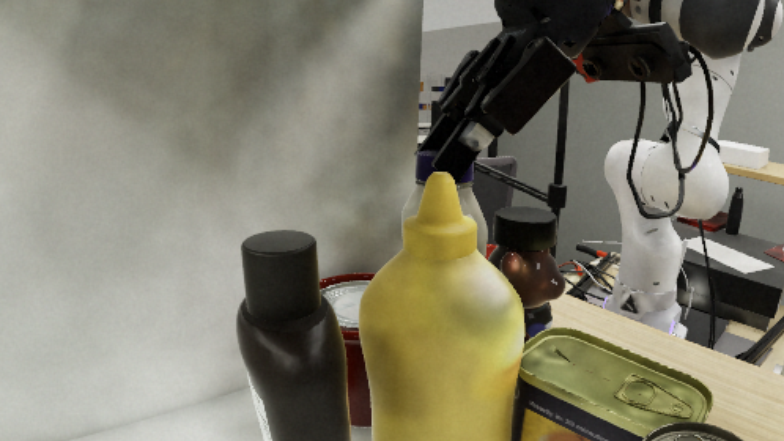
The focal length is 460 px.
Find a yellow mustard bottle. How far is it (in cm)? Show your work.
Position in the image: (446, 380)
Edges: (367, 370), (519, 370)
Span in the image = 519 − 367 = 152 px
Physical span ≈ 7.3 cm
Distance from the camera = focal length × physical span ÷ span in the image = 460 × 7.3 ÷ 152 = 22.1 cm
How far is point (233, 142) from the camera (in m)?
0.267
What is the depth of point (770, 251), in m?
1.119
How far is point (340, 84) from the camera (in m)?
0.312
